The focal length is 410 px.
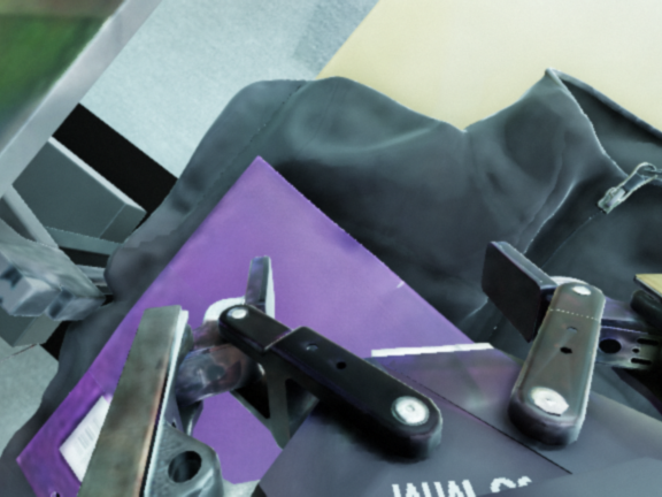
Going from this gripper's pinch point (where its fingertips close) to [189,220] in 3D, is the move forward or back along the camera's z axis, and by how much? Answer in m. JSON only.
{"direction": "forward", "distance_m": 0.090}

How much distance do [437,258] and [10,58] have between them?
23.5 cm

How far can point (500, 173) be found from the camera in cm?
22.1

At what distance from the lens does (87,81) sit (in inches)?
7.63

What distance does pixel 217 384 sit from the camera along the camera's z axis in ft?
0.370

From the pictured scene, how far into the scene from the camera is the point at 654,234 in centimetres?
22.5

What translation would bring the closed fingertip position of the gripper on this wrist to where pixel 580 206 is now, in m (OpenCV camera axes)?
(0.119, -0.026, 0.054)

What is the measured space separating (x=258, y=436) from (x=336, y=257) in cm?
10.3

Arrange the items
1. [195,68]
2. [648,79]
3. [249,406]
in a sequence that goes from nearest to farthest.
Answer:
1. [249,406]
2. [648,79]
3. [195,68]

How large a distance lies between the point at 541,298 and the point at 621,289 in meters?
0.132

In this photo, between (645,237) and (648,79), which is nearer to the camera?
(645,237)

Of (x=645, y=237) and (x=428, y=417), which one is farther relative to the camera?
(x=645, y=237)

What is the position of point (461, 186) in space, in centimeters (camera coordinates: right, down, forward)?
(7.1, -3.4, 22.8)

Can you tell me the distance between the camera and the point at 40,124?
0.613 feet

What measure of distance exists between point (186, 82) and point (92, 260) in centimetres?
61.2

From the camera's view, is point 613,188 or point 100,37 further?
point 613,188

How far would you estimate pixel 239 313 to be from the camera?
11.1 cm

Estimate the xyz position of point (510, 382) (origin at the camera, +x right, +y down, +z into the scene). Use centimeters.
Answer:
(3.9, 2.9, 9.0)

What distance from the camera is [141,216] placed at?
2.889ft

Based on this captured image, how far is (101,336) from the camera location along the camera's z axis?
23.9 cm

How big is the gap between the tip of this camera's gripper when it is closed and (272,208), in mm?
69

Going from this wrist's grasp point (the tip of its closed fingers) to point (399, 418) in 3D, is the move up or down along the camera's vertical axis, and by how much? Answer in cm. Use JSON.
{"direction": "down", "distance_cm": 2.7}

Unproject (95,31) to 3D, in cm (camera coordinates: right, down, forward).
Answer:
(-10.8, -9.9, 18.4)

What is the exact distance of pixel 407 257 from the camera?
242mm

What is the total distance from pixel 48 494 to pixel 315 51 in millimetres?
1032

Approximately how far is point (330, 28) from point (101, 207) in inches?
27.56

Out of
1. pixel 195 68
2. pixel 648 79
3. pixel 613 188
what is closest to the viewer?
pixel 613 188
